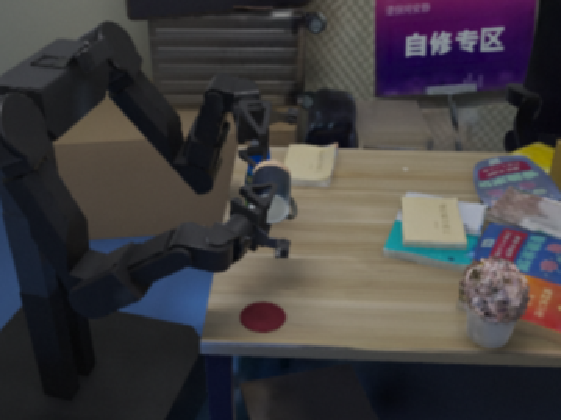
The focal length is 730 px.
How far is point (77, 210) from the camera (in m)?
1.400
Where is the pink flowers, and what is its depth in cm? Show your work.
Location: (503, 298)
Edge pixels: (462, 307), (527, 295)
Size in the image = sqrt((527 - 462)^2 + (307 - 295)^2) = 66 px
Real size: about 11.8 cm
Depth = focal length * real size / size in the image = 730 * 11.8 / 66 = 130.5 cm
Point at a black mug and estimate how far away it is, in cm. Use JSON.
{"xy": [277, 213], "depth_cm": 145.3}
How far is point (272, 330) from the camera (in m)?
1.431
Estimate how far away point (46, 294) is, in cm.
172.7
